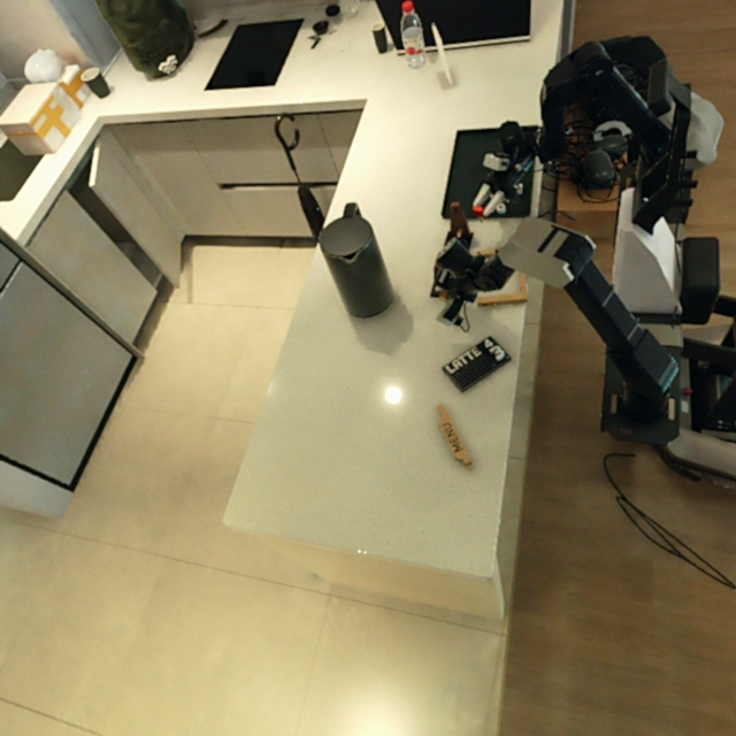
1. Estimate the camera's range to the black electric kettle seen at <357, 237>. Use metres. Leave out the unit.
1.24
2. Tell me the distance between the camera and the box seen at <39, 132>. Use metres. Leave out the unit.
2.09
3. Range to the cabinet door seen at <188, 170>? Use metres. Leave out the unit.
2.44
